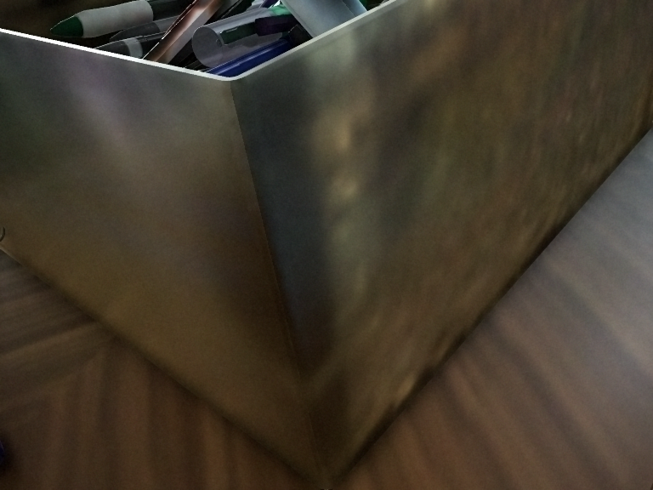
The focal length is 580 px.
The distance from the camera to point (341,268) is 11cm.
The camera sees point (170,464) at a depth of 16cm.
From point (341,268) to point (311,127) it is 3cm.
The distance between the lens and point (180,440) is 16cm.
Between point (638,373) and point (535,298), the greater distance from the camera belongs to point (535,298).
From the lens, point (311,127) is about 9cm away.
